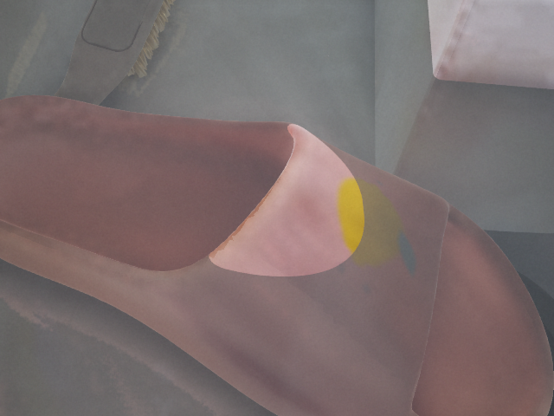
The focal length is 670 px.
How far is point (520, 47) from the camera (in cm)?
24.3
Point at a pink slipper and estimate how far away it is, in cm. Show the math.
Location: (294, 227)
Edges: (262, 198), (353, 253)
Size in the image = √((353 - 262)² + (253 - 198)²) = 106 px
Actual size ≈ 3.6 cm
Depth = focal length × actual size / size in the image = 670 × 3.6 / 106 = 22.8 cm
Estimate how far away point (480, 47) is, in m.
0.244
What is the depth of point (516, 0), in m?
0.227
